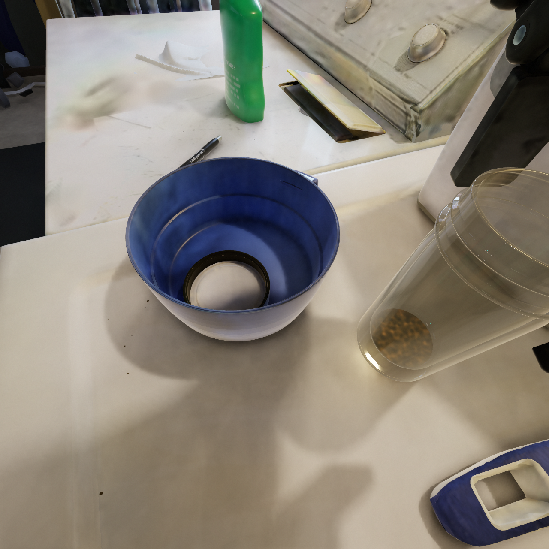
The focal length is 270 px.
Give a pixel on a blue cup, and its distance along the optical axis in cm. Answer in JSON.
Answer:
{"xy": [294, 245], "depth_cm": 19.0}

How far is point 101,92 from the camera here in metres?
0.467

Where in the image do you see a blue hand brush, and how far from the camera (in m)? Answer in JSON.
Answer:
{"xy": [455, 496], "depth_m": 0.108}

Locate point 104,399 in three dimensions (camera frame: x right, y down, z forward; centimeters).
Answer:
(-8.5, 6.3, 13.3)

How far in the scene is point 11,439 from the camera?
0.120 m

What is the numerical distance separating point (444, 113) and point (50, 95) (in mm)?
636

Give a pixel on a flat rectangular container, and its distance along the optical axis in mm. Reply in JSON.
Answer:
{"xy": [361, 121], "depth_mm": 423}

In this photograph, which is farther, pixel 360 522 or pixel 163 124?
pixel 163 124

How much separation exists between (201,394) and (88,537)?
0.209 ft

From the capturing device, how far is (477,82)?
380mm

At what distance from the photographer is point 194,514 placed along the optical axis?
11.2 centimetres

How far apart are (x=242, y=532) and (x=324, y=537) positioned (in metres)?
0.034

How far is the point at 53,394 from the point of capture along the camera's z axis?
0.429ft

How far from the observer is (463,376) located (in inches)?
5.89

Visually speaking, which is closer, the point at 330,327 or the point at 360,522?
the point at 360,522

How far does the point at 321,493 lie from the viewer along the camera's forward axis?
0.118 meters

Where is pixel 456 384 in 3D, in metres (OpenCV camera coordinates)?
(0.100, 0.061, 0.147)

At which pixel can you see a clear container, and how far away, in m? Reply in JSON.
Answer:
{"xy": [472, 297], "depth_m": 0.080}

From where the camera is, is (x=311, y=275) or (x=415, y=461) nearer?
(x=415, y=461)

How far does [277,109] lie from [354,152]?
0.568 feet

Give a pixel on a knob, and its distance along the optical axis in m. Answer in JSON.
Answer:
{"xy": [422, 46], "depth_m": 0.380}

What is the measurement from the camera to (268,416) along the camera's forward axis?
13.3 cm

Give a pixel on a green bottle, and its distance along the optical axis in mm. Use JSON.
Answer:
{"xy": [243, 18], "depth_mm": 335}
